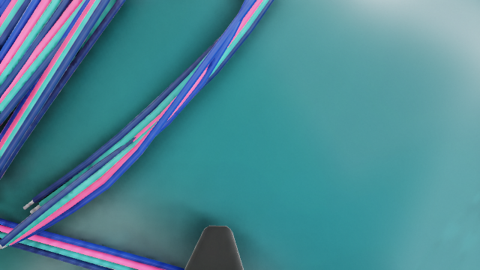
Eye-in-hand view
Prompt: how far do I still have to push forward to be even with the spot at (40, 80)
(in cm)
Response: 1

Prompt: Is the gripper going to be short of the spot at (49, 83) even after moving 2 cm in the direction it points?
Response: no

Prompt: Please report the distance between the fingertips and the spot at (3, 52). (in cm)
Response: 5

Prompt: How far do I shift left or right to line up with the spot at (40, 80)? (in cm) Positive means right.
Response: -3

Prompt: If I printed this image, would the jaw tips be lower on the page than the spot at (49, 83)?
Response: yes

